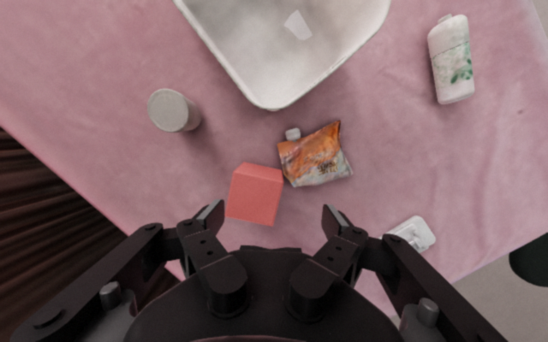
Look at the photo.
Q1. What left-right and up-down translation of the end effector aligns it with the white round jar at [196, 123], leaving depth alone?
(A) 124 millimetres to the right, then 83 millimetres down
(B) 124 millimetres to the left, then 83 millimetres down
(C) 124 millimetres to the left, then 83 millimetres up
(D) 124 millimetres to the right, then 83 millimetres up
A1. C

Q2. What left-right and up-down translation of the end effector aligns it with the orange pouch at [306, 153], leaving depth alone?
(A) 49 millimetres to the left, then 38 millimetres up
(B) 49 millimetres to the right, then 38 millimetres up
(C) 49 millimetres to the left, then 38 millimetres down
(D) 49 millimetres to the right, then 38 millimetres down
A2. B

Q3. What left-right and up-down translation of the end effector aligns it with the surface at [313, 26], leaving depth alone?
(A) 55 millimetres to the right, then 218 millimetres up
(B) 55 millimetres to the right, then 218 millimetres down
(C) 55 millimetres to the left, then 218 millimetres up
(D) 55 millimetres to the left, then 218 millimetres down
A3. A

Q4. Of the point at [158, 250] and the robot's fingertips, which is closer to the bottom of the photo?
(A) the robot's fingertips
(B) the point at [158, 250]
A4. B

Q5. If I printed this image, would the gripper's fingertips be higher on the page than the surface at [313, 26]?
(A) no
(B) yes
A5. A

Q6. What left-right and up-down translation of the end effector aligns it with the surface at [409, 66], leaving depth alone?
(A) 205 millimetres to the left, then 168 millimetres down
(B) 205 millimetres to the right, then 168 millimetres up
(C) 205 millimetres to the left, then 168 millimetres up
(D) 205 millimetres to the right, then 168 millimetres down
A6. B

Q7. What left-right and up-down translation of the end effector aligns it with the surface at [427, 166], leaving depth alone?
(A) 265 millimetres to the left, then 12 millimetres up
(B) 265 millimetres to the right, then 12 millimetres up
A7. B

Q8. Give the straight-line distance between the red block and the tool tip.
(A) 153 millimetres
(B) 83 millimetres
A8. B

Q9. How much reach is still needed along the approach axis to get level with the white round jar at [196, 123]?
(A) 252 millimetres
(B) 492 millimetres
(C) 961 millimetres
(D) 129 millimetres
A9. D

